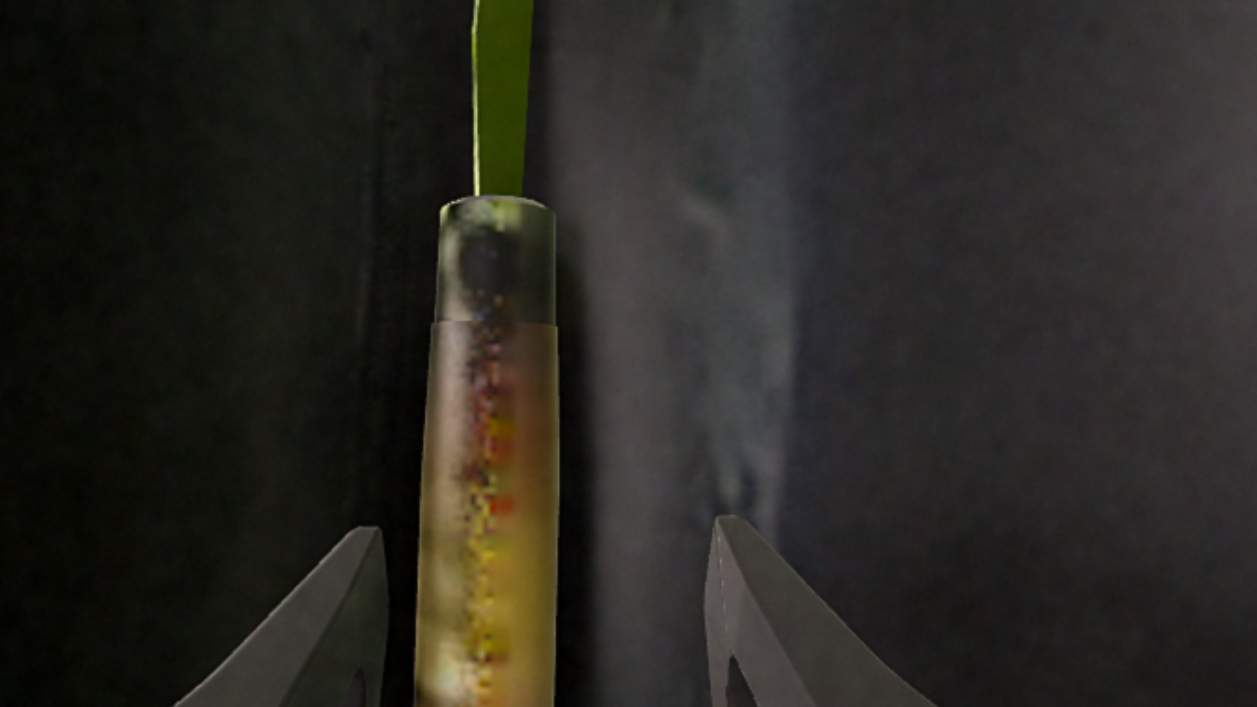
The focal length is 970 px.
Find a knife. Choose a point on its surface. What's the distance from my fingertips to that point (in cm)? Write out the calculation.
Where the fingertips would meet: pixel (546, 566), depth ≈ 11.2 cm
Knife: pixel (493, 291), depth ≈ 17.5 cm
Forward = object depth - fingertip depth = 17.5 - 11.2 = 6.3 cm
Right of the fingertips ≈ -1.1 cm
Down from the fingertips ≈ -3.4 cm
Distance = √(forward² + right² + down²) = √(6.3² + (-1.1)² + (-3.4)²) = 7.2 cm
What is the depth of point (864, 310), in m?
0.162
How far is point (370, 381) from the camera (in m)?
0.198
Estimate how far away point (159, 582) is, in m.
0.175
